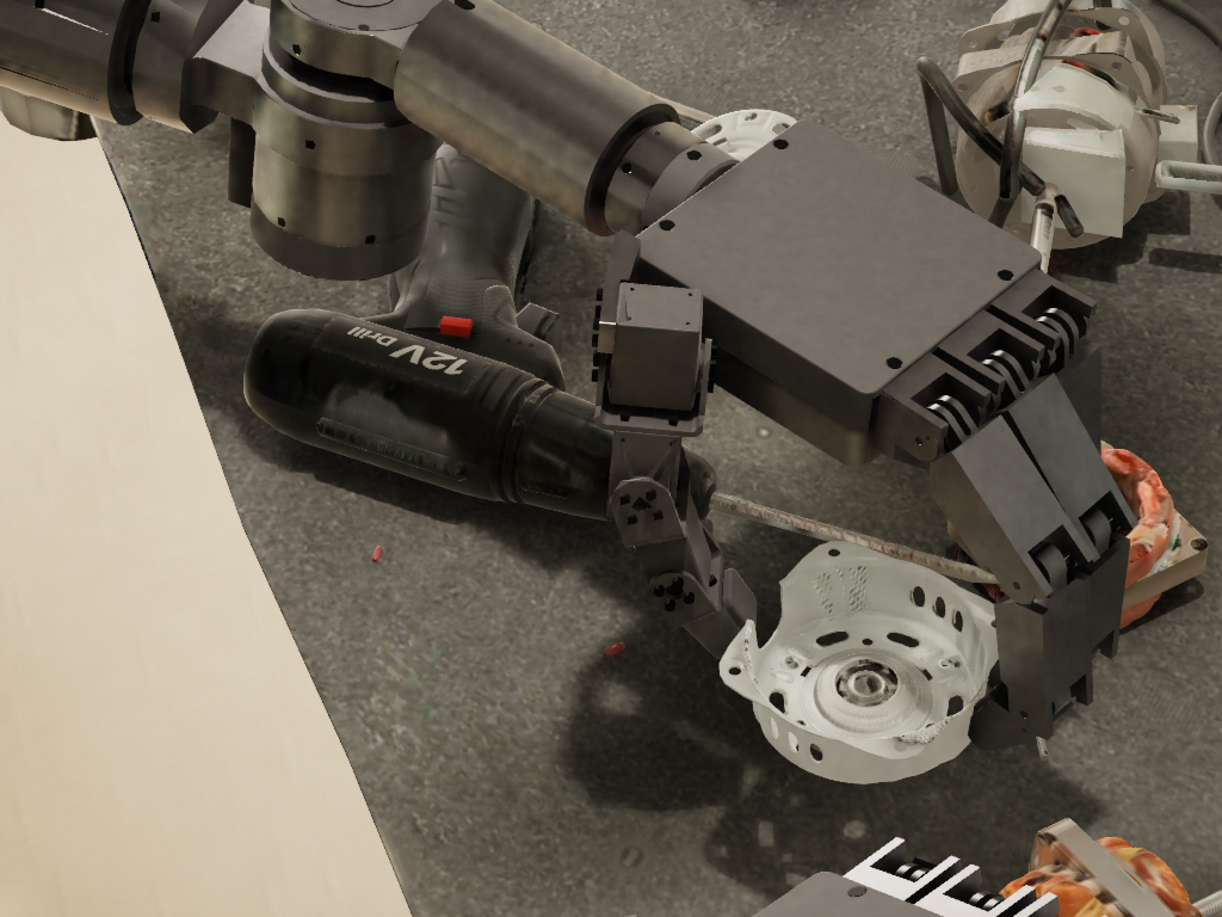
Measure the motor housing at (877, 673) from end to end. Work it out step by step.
Actual size ≈ 8.3 cm
Opposite edges: (742, 628), (974, 705)
Apparent size = √((974 − 742)² + (705 − 628)²) = 244 px
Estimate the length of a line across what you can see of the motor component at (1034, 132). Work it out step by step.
Actual size ≈ 10.6 cm
Opposite edges: (939, 176), (1164, 75)
Apparent size = √((1164 − 939)² + (176 − 75)²) = 247 px
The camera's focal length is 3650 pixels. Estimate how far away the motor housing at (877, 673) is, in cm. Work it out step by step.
Distance = focal length × actual size ÷ apparent size = 3650 × 8.3 ÷ 244 = 124.2 cm
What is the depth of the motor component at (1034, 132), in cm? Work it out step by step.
Distance = focal length × actual size ÷ apparent size = 3650 × 10.6 ÷ 247 = 156.6 cm
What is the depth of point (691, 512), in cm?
120.6
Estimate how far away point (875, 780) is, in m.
1.19
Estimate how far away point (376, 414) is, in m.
1.37
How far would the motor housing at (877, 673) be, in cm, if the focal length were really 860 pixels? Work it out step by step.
Distance = focal length × actual size ÷ apparent size = 860 × 8.3 ÷ 244 = 29.3 cm
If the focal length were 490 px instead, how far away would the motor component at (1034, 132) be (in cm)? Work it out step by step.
Distance = focal length × actual size ÷ apparent size = 490 × 10.6 ÷ 247 = 21.0 cm
